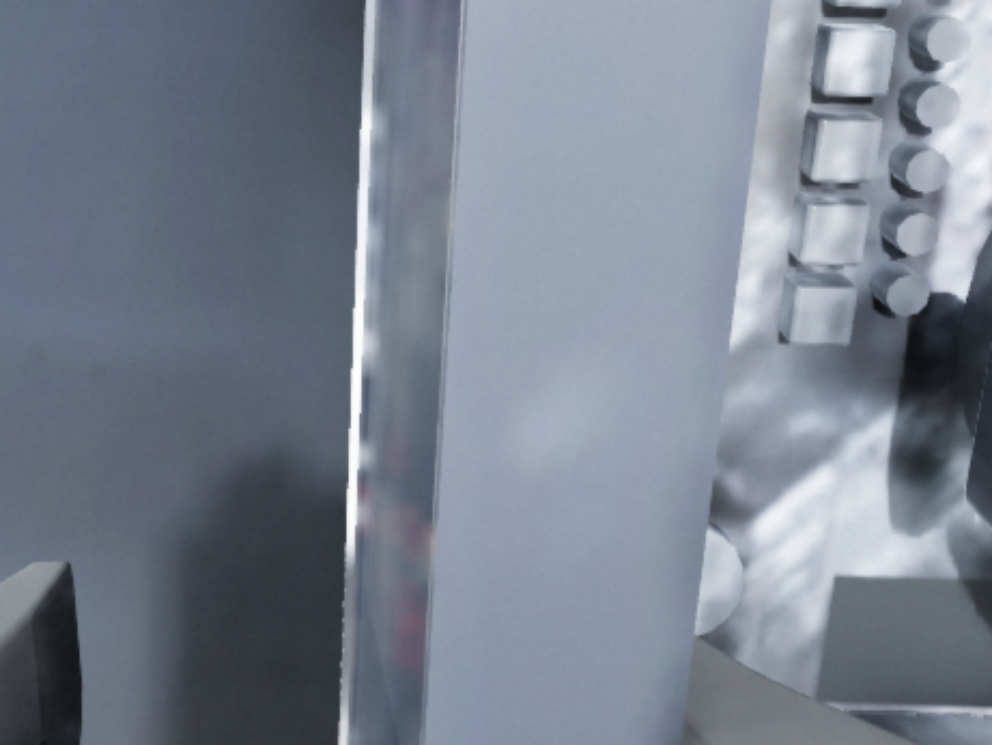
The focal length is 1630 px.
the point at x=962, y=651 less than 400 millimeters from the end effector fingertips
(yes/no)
Yes.
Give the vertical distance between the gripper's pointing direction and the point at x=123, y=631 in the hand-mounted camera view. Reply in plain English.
The point at x=123, y=631 is 204 millimeters down.
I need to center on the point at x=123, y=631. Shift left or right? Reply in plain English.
Left, as far as I can tell.
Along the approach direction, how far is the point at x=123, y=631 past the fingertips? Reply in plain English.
That'd be 288 millimeters.
